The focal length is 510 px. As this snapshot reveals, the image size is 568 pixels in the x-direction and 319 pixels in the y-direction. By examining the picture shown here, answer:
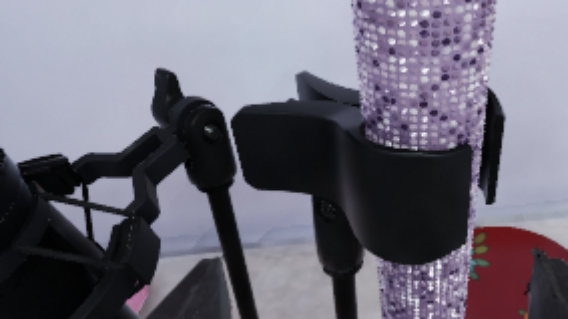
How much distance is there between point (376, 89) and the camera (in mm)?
145

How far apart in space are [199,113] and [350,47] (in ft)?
1.020

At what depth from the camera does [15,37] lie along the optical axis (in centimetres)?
49.7

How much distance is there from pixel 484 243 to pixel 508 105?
154 mm

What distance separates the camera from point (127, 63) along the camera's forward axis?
19.99 inches

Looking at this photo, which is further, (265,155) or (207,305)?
(265,155)

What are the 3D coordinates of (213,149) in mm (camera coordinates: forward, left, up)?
(217, 27, 4)

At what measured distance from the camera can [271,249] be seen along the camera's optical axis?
58.3 cm

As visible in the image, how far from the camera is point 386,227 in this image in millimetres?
159

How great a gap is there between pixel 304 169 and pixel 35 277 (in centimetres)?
9.3

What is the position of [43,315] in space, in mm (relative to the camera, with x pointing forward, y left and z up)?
(181, 77, -52)

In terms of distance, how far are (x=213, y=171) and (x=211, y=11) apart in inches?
11.51

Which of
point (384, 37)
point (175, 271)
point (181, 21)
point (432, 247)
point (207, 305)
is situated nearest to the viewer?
point (207, 305)

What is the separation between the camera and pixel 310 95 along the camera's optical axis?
0.204 meters

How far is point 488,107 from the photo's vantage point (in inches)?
6.70

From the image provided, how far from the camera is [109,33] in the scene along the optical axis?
1.614 ft

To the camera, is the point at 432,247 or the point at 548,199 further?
the point at 548,199
